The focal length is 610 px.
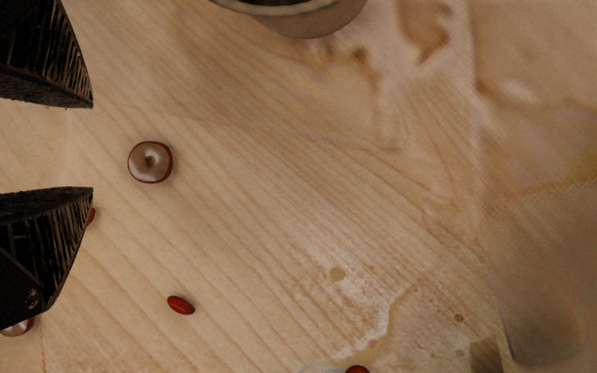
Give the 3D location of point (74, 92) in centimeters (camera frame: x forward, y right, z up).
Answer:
(17.0, -6.3, 2.6)

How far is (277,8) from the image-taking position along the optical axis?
0.499 feet

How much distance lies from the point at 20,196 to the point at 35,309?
3.6cm

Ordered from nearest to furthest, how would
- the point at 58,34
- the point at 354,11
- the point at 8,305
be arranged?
the point at 8,305
the point at 58,34
the point at 354,11

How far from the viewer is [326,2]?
15.1 centimetres

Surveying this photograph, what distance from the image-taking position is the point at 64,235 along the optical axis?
16.3cm

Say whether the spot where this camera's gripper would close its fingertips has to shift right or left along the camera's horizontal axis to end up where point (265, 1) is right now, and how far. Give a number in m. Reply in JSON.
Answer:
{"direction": "right", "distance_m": 0.058}

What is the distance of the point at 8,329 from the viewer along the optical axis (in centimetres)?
24.6

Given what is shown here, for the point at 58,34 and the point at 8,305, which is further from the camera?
the point at 58,34

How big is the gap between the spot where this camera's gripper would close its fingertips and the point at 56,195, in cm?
3.1

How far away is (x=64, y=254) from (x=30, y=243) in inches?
0.82

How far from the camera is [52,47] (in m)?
0.15

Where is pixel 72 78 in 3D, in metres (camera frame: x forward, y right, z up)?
(0.168, -0.062, 0.030)

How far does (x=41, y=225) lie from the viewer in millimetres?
150

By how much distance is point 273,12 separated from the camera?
0.15m

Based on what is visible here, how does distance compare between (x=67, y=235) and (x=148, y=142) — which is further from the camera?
(x=148, y=142)

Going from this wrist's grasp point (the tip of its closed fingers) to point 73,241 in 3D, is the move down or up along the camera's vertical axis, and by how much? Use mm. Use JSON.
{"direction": "down", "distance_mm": 28}

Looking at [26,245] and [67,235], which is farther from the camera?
[67,235]

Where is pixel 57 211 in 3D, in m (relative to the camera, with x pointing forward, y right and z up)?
(0.158, -0.063, -0.007)

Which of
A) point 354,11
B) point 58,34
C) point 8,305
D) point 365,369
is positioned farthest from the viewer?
point 365,369

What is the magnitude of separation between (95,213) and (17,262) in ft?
0.36

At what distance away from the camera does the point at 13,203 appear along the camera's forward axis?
0.503 feet

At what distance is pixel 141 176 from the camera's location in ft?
0.78

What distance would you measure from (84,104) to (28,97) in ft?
0.06

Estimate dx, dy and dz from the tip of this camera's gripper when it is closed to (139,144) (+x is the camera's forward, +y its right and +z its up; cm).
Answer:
(4.2, 0.8, 0.4)

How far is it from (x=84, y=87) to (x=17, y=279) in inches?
2.54
